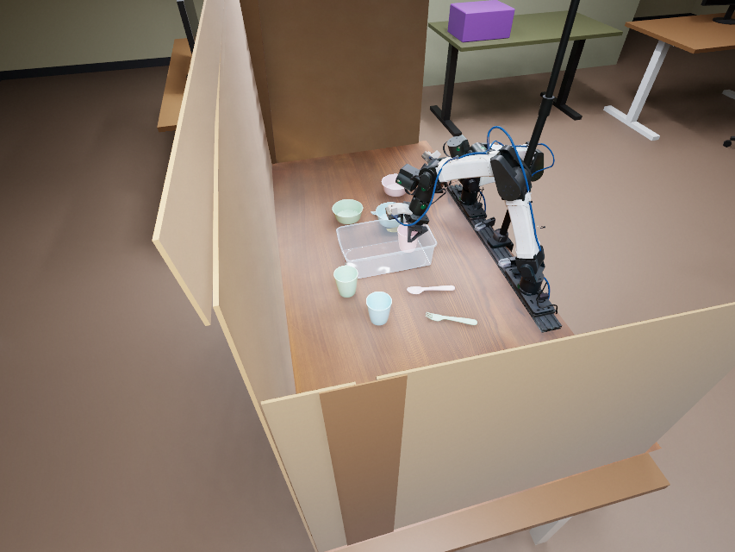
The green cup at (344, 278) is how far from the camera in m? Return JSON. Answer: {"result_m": 1.39}
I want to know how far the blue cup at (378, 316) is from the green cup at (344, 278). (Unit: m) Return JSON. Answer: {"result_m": 0.21}
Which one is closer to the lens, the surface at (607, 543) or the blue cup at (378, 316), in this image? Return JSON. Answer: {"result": "blue cup at (378, 316)"}
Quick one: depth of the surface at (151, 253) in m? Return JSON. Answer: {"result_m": 2.67}
